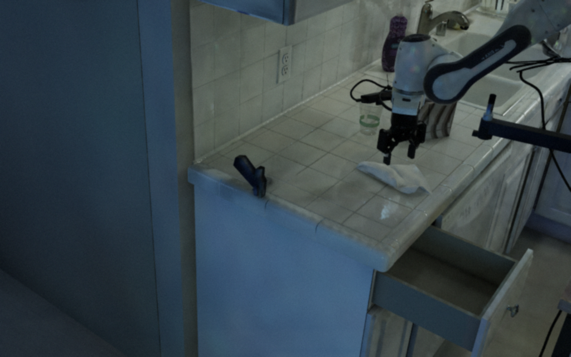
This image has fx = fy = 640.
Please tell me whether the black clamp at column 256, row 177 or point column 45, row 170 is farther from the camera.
Point column 45, row 170.
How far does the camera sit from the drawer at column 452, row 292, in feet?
5.5 feet.
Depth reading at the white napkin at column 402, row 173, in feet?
6.0 feet.
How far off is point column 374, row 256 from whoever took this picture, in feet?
5.0 feet.
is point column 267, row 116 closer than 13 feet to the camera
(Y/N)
Y.
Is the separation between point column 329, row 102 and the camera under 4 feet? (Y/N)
N.
